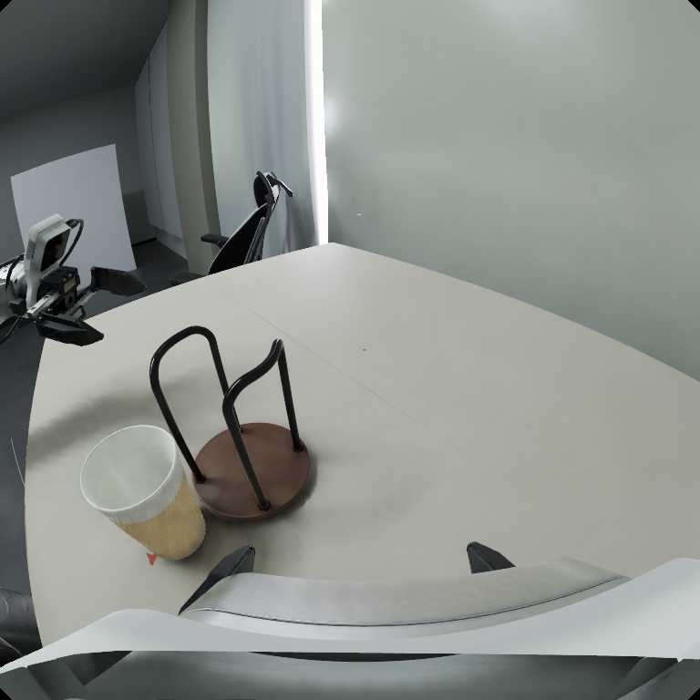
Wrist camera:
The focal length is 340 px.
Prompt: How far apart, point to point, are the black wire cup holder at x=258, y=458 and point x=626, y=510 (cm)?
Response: 33.2cm

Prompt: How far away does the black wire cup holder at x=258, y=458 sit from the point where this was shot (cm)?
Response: 26.9cm

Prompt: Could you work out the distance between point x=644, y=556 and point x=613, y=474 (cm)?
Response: 9.1cm

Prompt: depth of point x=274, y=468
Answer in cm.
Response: 26.1cm

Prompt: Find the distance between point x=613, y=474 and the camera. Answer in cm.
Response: 23.4cm

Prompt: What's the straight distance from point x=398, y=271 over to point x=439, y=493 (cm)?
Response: 53.2cm

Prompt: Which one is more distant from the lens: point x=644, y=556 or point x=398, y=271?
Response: Point x=398, y=271

